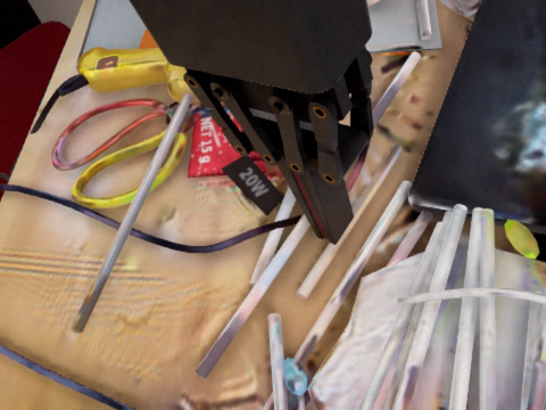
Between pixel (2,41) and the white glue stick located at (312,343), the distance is 0.893 m.
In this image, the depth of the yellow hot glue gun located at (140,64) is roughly 0.384 m.
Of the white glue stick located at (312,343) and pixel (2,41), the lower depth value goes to the white glue stick located at (312,343).
